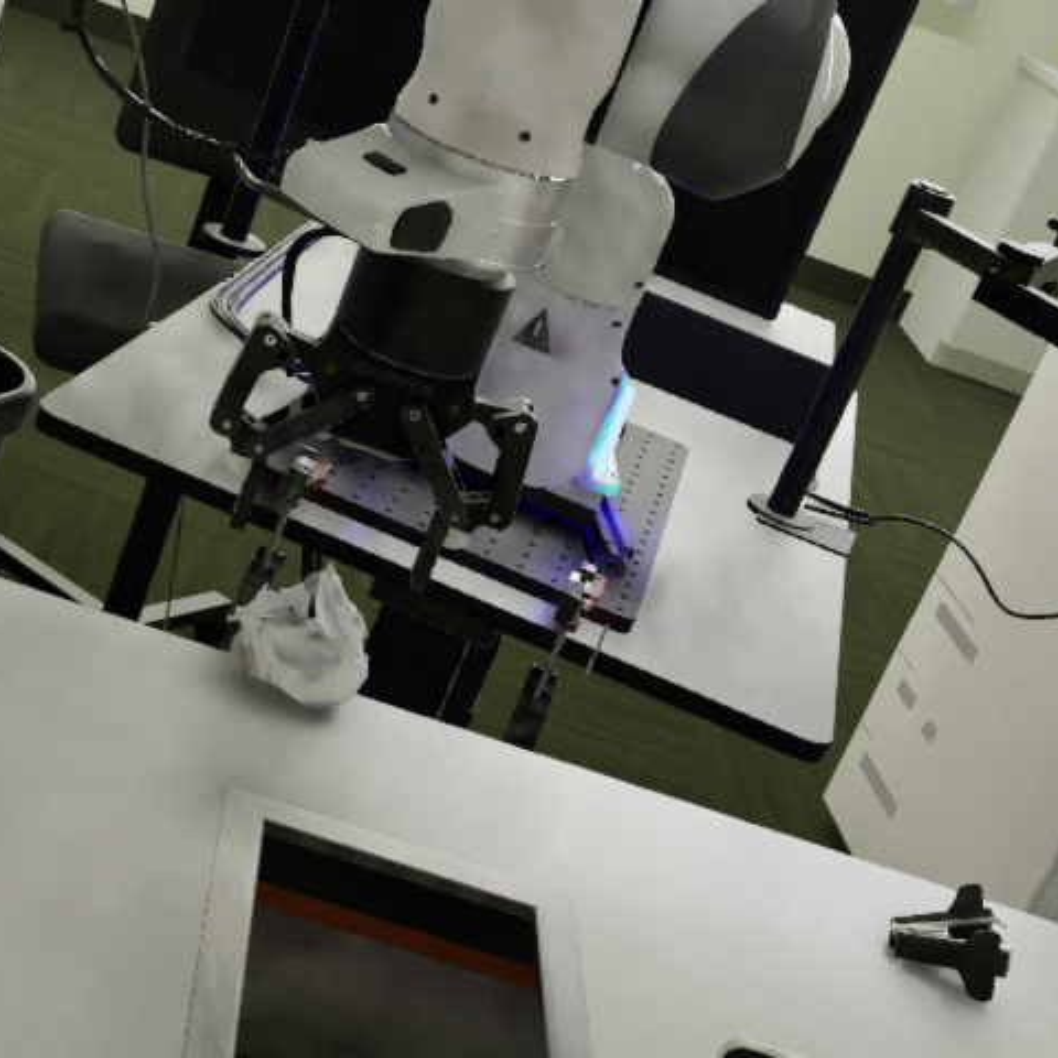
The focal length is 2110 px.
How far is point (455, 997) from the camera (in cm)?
108.6
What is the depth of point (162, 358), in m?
1.66
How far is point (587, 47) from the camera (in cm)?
89.4
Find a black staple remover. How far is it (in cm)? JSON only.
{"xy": [964, 948], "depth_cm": 99.8}
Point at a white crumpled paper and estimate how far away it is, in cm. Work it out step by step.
Location: (309, 664)
Endpoints: (279, 593), (317, 707)
Span in the image = sqrt((317 - 279)**2 + (707 - 593)**2) = 120 px
Physical span ~ 5.8 cm
Depth = focal length * physical span / span in the image = 2110 * 5.8 / 120 = 102.0 cm
